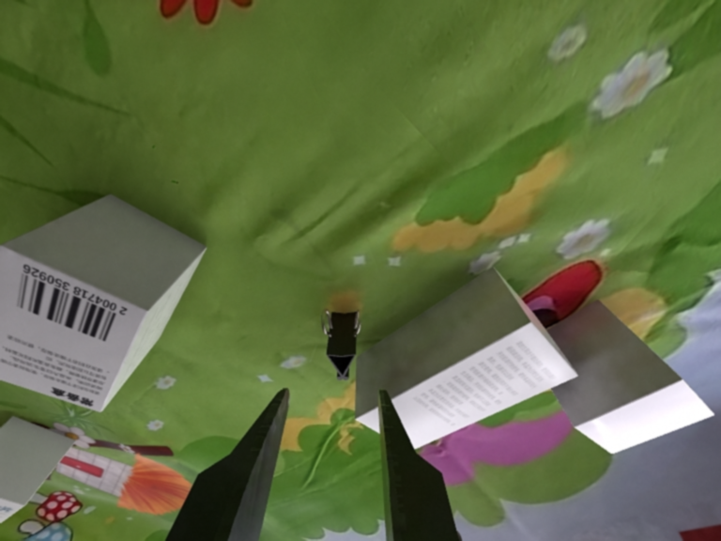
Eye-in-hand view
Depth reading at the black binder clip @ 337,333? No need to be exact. 13 cm
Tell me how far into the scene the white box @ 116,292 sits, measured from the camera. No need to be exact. 9 cm
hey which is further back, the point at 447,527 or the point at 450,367 The point at 450,367
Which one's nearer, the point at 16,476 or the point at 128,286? The point at 128,286
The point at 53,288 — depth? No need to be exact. 8 cm
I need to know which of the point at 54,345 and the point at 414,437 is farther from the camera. The point at 414,437
